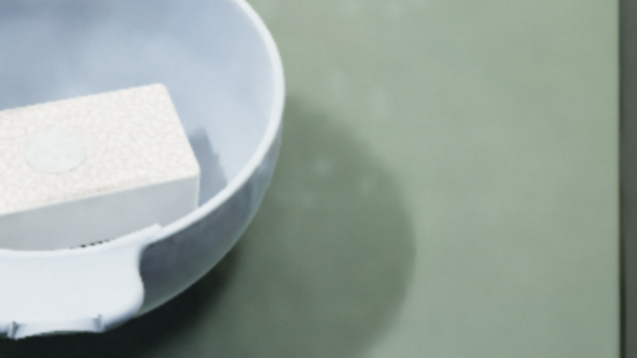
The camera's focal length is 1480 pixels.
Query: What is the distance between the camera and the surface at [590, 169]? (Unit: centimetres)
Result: Around 44.7cm
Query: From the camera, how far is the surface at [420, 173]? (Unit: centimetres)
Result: Around 44.4cm
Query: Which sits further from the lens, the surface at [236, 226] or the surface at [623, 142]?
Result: The surface at [623, 142]
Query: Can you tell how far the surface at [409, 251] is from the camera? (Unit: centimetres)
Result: Around 42.4cm
